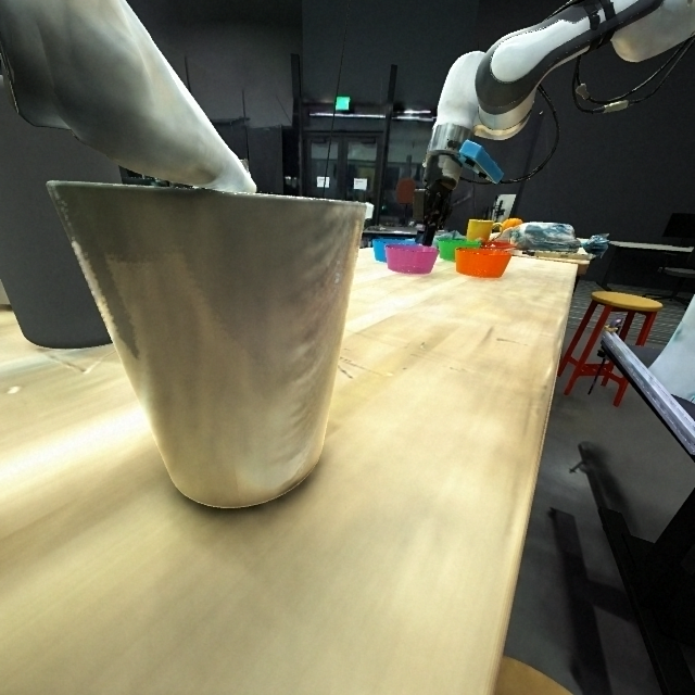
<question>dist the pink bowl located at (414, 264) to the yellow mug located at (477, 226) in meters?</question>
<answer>0.666 m</answer>
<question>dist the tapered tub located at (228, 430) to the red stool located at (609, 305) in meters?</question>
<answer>2.301 m</answer>
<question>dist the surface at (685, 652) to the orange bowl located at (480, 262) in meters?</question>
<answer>1.238 m</answer>
